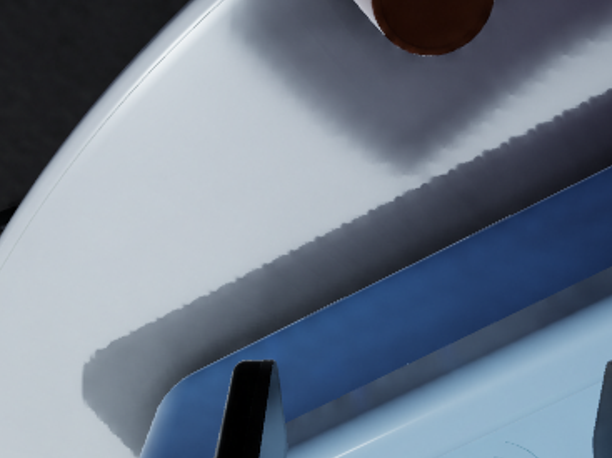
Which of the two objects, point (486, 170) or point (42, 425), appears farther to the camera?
point (42, 425)

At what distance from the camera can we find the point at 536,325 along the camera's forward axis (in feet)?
0.715

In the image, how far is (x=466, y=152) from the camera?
0.292 metres

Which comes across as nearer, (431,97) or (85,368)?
(431,97)

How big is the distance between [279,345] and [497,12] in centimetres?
13.3

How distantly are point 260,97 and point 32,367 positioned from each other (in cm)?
13.1

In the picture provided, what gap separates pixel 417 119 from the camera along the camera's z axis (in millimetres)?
285

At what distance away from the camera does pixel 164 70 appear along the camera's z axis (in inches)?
10.75

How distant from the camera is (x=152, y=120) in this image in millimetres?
281

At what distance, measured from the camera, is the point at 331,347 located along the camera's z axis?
290 millimetres

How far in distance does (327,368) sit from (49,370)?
10.9 centimetres

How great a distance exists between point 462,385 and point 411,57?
109mm

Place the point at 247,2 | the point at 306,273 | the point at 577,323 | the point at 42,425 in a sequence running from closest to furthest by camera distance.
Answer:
the point at 577,323
the point at 247,2
the point at 306,273
the point at 42,425

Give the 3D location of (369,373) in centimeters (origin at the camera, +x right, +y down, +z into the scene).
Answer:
(1.9, 4.4, 26.6)

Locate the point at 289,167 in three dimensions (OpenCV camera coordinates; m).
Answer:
(-0.005, -0.020, 0.292)

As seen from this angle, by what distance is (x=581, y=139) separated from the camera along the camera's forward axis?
292 mm

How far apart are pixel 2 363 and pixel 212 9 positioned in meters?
0.150

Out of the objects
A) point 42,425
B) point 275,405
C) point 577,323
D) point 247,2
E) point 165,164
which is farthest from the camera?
point 42,425

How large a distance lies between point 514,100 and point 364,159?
5.3 centimetres

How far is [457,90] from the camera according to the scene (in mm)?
281

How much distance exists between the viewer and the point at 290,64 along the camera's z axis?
27.4cm

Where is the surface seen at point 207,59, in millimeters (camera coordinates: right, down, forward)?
(-30, -52, 272)

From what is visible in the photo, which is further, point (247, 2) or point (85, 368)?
point (85, 368)
